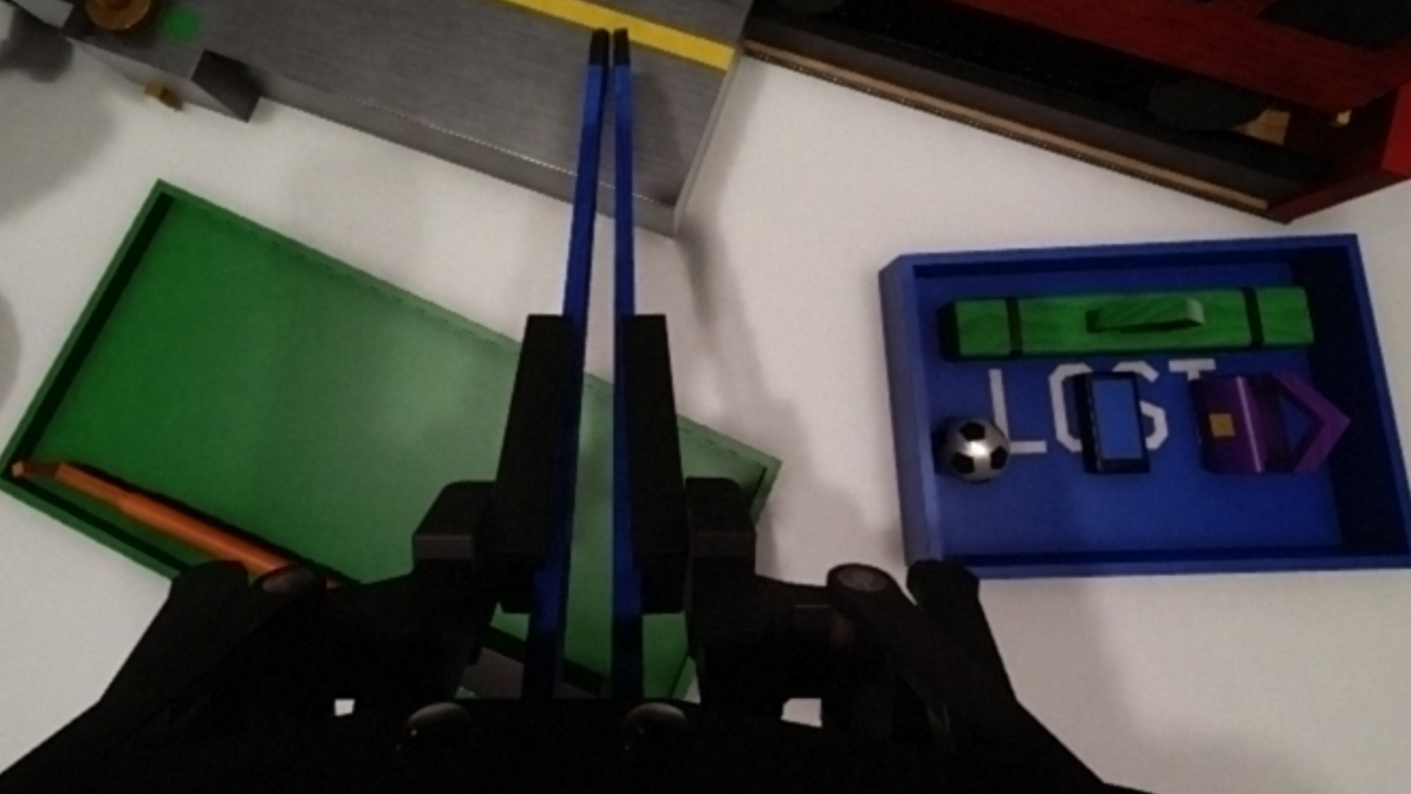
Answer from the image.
The actual length of the phone at pixel (1104,442) is close to 3.4cm.
Taking depth into account, the pole at pixel (194,529) and the phone at pixel (1104,442) are 30.8cm apart.
For the case at pixel (1233,313), the width is 2.1cm.
The overall length of the case at pixel (1233,313) works out to 11.6cm.
